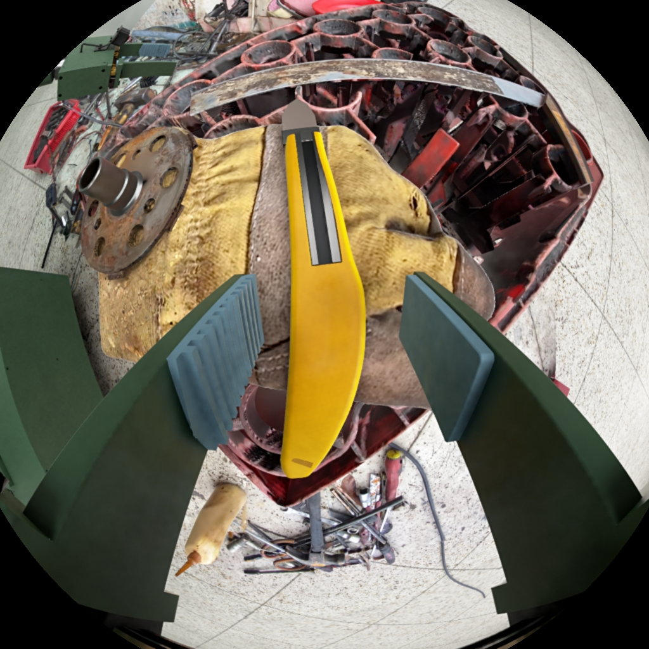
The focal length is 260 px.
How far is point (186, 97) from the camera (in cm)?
11.8
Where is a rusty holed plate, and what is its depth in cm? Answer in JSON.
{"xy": [143, 179], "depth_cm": 9.9}
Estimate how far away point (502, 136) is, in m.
0.214
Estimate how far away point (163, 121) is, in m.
0.113
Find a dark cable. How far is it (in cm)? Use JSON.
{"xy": [422, 472], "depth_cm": 38.9}
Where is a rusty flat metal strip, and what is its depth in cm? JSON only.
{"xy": [199, 104], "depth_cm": 10.7}
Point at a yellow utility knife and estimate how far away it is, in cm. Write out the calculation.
Location: (314, 228)
Edges: (291, 288), (363, 288)
Span in the image = 363 - 291 = 72 px
Actual span ≈ 2.5 cm
Distance = focal length * actual span / span in the image = 260 * 2.5 / 72 = 9.0 cm
